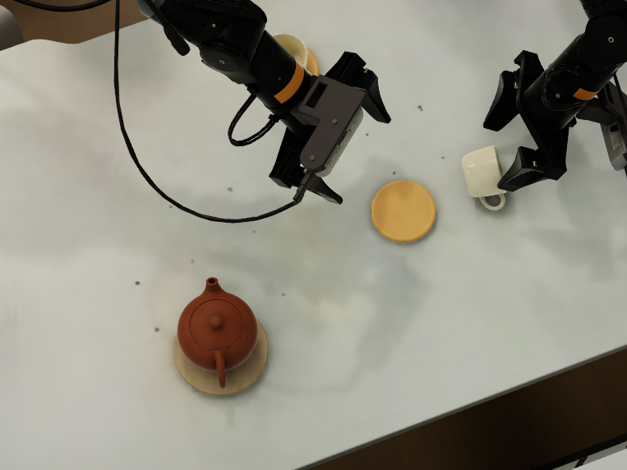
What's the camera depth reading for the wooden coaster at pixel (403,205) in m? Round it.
Looks like 2.2 m.
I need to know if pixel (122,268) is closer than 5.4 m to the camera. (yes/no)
yes
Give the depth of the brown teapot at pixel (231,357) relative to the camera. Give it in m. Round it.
Looks like 2.1 m.
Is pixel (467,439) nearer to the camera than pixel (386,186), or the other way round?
Pixel (386,186) is nearer the lens.
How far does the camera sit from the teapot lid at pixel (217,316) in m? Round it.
2.1 m.
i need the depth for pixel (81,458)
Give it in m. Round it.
Around 2.2 m.
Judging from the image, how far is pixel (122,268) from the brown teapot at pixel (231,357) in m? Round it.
That's roughly 0.2 m.
